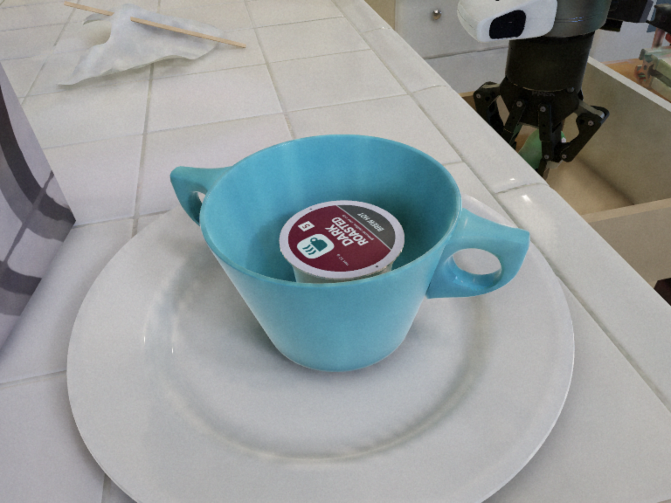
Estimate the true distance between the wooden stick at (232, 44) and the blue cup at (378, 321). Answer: 435mm
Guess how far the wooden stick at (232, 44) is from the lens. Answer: 529mm
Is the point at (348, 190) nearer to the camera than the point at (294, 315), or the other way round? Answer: the point at (294, 315)
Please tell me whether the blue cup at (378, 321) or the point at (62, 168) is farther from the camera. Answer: the point at (62, 168)
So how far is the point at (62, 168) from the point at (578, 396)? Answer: 351mm
